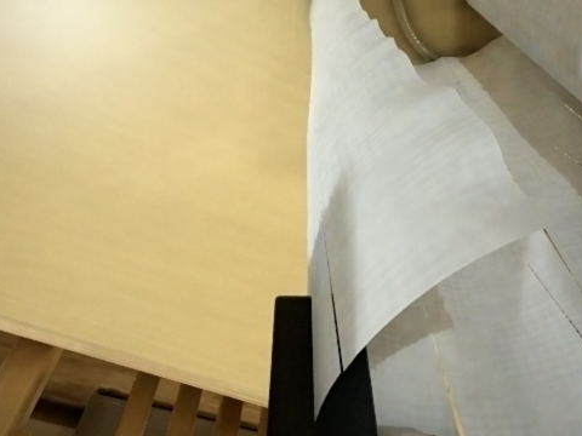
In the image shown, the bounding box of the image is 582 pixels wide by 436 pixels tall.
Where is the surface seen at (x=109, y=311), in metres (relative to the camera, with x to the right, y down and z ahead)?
(-0.146, 0.076, 0.425)

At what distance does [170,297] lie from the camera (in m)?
0.415

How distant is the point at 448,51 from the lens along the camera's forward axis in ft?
1.011

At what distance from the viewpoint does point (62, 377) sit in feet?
5.227

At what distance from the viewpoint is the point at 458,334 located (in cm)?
11.8

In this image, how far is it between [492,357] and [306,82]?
24.2 cm

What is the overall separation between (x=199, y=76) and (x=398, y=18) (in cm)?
12.4

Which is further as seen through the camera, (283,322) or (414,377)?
(414,377)

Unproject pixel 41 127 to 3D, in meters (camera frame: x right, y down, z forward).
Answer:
(-0.163, -0.059, 0.345)

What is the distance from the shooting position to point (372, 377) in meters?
0.107

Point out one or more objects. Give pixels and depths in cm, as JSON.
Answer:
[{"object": "metal paper towel holder", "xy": [399, 12], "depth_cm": 29.4}]

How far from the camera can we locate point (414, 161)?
7.6 cm

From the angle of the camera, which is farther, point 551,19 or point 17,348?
point 17,348

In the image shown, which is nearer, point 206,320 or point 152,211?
point 152,211

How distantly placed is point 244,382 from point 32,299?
188 mm

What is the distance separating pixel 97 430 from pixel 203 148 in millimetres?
1394

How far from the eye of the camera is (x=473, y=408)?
10.1 centimetres

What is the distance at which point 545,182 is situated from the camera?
0.152 m
